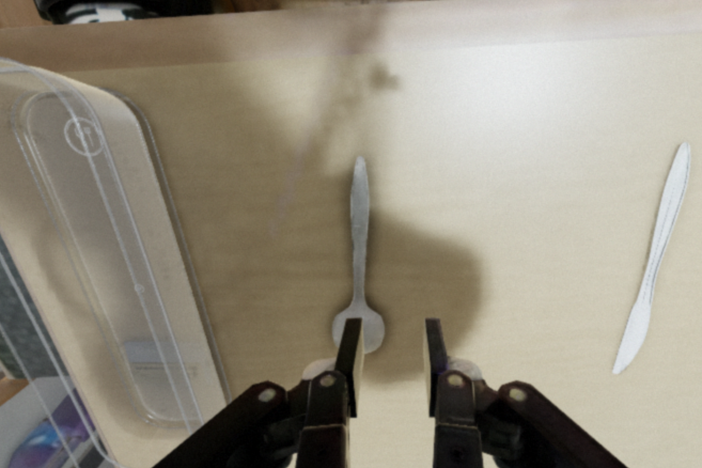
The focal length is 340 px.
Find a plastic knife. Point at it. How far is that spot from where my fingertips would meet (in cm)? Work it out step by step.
Where the fingertips would meet: at (392, 335), depth ≈ 15.9 cm
Plastic knife: at (683, 152), depth ≈ 19.6 cm
Forward = object depth - fingertip depth = 19.6 - 15.9 = 3.7 cm
Right of the fingertips ≈ 16.7 cm
Down from the fingertips ≈ -9.5 cm
Straight-line distance = √(forward² + right² + down²) = √(3.7² + 16.7² + (-9.5)²) = 19.6 cm
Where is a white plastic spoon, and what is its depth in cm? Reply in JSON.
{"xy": [358, 220], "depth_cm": 20.5}
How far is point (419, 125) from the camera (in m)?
0.193
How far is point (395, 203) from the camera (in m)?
0.209
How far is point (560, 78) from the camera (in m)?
0.185
